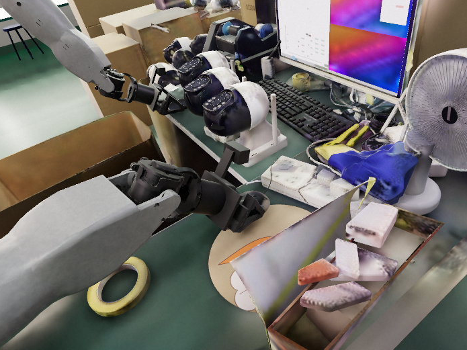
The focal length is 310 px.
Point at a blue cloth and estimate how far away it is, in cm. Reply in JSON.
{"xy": [400, 164], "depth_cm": 51.1}
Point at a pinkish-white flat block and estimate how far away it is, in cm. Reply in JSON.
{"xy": [332, 299], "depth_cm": 35.4}
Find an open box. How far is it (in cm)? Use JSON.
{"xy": [306, 344], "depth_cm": 43.2}
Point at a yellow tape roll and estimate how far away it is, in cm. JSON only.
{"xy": [140, 284], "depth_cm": 53.2}
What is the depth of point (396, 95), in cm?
72.3
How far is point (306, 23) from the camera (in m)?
0.879
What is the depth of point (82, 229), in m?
0.343
